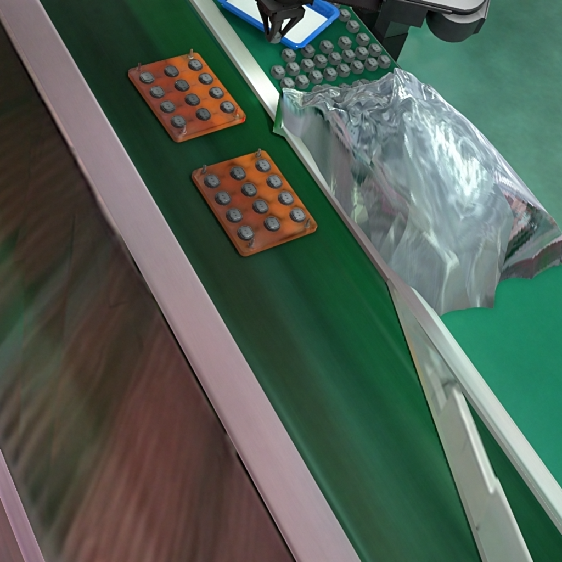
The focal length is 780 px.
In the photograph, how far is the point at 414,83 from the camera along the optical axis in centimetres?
141.8

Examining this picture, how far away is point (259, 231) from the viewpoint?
1.307 m

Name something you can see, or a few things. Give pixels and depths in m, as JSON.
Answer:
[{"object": "blue tray", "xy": [329, 12], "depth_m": 1.663}, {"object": "orange fixture", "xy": [256, 179], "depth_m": 1.370}]

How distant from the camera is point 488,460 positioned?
45.36 inches

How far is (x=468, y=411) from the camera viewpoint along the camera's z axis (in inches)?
46.94

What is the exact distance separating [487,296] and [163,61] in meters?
0.745

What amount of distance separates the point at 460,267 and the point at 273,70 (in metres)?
0.557

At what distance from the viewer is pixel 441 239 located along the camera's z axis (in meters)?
1.258

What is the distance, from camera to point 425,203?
4.210 feet

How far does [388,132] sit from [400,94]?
0.304 ft

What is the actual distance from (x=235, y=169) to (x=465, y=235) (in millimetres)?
411

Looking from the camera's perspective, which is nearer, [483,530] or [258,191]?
[483,530]

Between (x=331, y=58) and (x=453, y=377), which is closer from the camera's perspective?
(x=453, y=377)

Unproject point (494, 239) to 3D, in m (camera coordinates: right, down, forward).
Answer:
(0.349, -0.068, 1.278)

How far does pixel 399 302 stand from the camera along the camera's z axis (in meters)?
1.281

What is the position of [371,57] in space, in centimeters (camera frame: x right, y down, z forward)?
(18.7, -45.9, 160.6)

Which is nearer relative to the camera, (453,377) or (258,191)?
(453,377)

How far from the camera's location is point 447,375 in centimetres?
122.1
